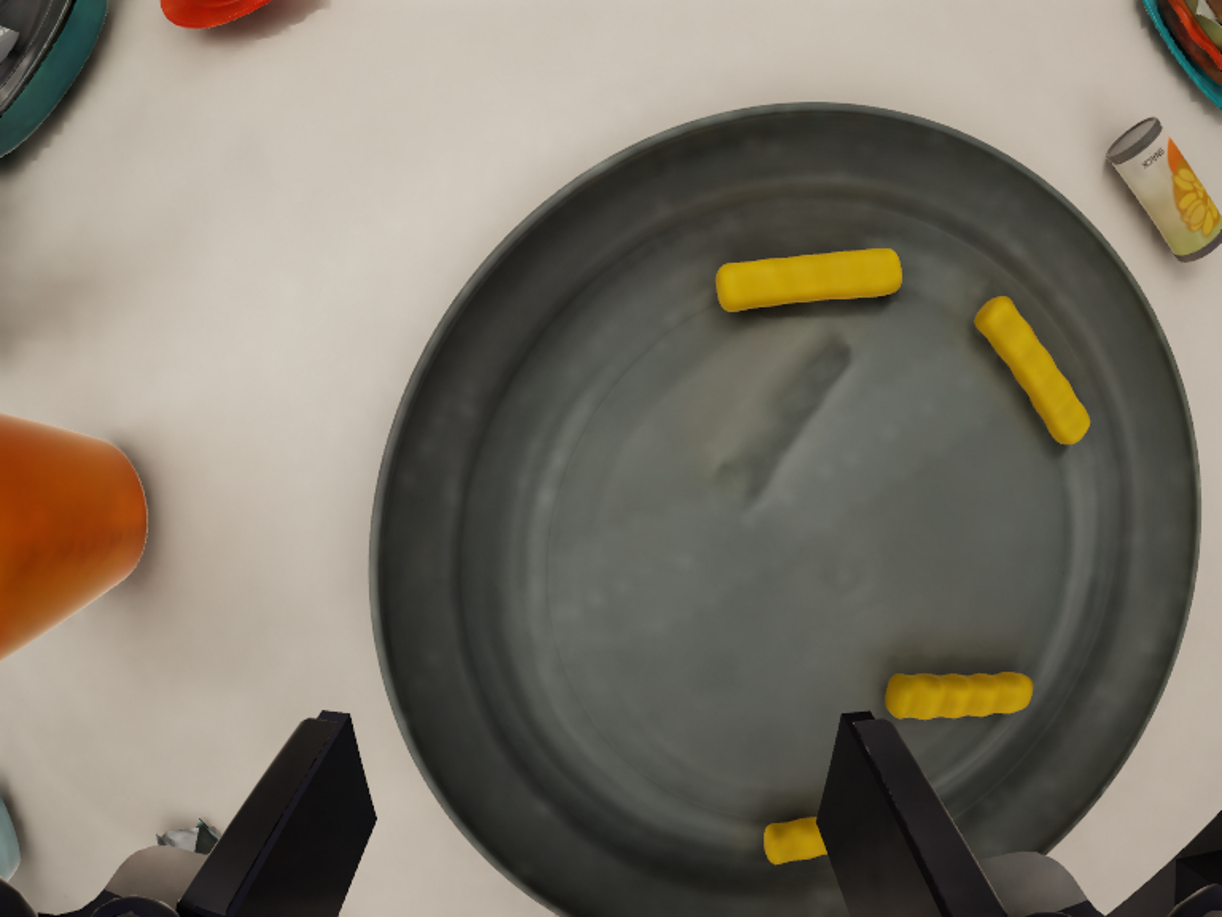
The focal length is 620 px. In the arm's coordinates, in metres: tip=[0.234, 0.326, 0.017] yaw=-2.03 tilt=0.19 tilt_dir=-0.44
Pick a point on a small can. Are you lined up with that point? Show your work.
Small can: pixel (1148, 145)
Where the gripper would land: (603, 601)
Offset right in the image ≈ 0.194 m
Offset up in the image ≈ 0.151 m
Image right, in the arm's axes = (cos(yaw), sin(yaw)) = (cos(-2.03), sin(-2.03)) = (-0.443, -0.896)
Image up, in the arm's axes = (-sin(yaw), cos(yaw)) = (0.896, -0.443)
Move = offset right × image right + offset up × image up = 0.194 × (-0.443, -0.896) + 0.151 × (0.896, -0.443) = (0.049, -0.241) m
Goal = tip + move = (0.234, 0.326) + (0.049, -0.241) = (0.283, 0.085) m
Distance to move = √(0.049² + (-0.241)²) = 0.246 m
Lined up (within 0.02 m)? 0.246 ≥ 0.02, so no
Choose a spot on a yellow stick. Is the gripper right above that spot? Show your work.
Yellow stick: pixel (818, 280)
Where the gripper would land: (603, 601)
Offset right in the image ≈ 0.058 m
Offset up in the image ≈ 0.087 m
Image right, in the arm's axes = (cos(yaw), sin(yaw)) = (cos(-2.03), sin(-2.03)) = (-0.443, -0.896)
Image up, in the arm's axes = (-sin(yaw), cos(yaw)) = (0.896, -0.443)
Move = offset right × image right + offset up × image up = 0.058 × (-0.443, -0.896) + 0.087 × (0.896, -0.443) = (0.052, -0.091) m
Goal = tip + move = (0.234, 0.326) + (0.052, -0.091) = (0.286, 0.235) m
Distance to move = √(0.052² + (-0.091)²) = 0.105 m
Lined up (within 0.02 m)? 0.105 ≥ 0.02, so no
